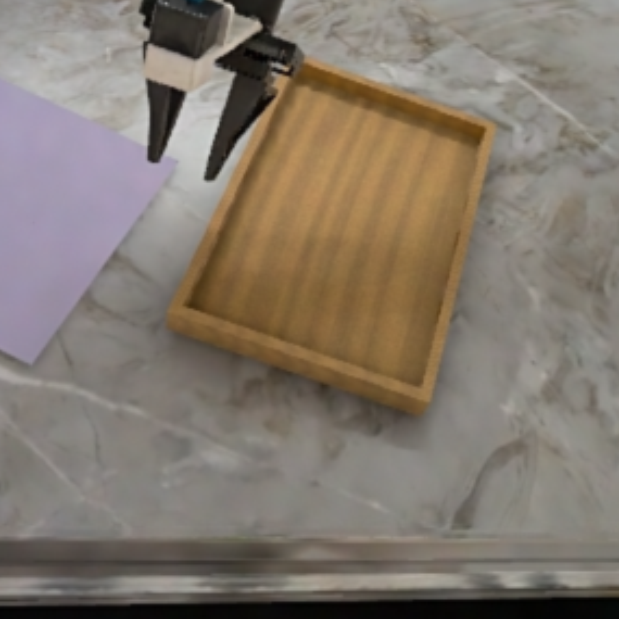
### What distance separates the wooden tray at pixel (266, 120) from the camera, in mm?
724 millimeters

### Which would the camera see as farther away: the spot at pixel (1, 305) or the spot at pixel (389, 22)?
The spot at pixel (389, 22)

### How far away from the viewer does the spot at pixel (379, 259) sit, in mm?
701 millimeters

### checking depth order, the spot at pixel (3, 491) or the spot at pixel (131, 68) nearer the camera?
The spot at pixel (3, 491)

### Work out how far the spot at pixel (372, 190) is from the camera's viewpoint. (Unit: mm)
730 millimeters

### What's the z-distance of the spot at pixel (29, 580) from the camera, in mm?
584 millimeters

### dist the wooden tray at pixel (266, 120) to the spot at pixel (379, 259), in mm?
147 millimeters

